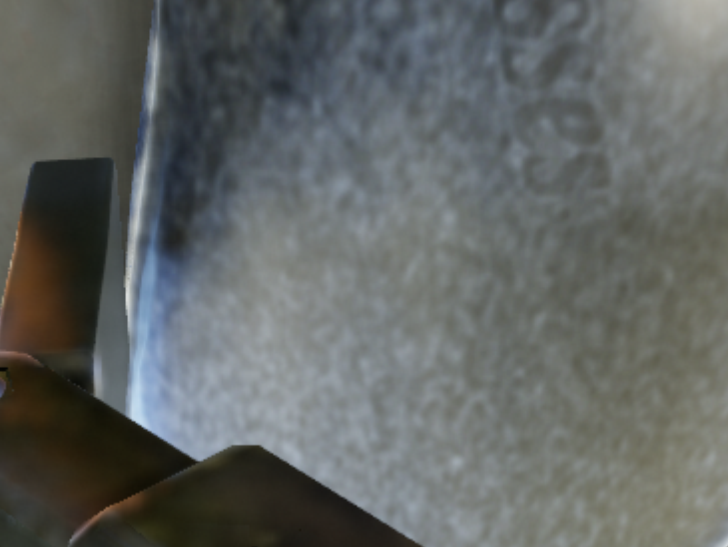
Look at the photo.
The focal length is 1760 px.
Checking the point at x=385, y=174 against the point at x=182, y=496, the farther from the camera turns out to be the point at x=385, y=174.
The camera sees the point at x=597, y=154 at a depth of 155 mm.
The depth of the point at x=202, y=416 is 170 mm.
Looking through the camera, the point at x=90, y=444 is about 107 mm away.
